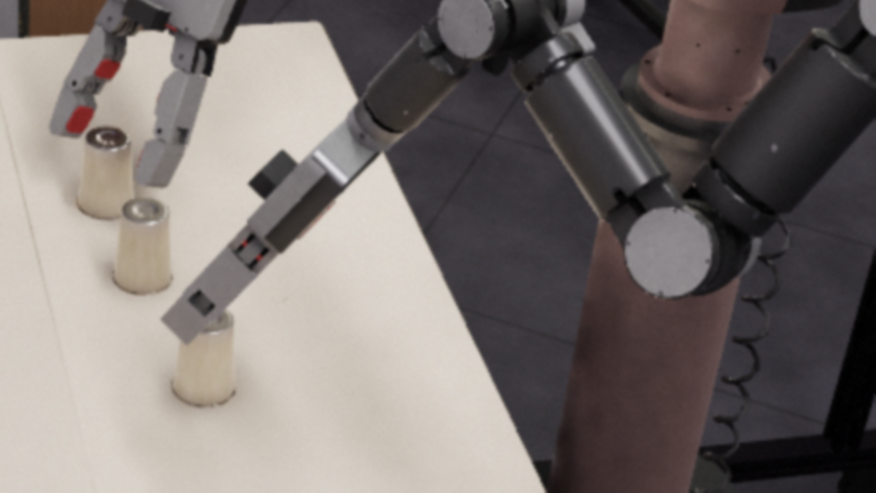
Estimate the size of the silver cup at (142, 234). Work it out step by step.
Actual size ≈ 9.7 cm
Endpoints: (142, 197), (142, 295)
Size in pixels = 295 - 197 = 98 px
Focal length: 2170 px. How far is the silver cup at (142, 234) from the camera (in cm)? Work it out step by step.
Depth = focal length * actual size / size in pixels = 2170 * 9.7 / 98 = 214.8 cm
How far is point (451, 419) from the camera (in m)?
2.032
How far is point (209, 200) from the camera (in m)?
2.287
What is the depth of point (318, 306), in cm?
215.4
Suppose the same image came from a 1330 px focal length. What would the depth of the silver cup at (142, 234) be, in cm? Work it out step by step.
Depth = focal length * actual size / size in pixels = 1330 * 9.7 / 98 = 131.6 cm
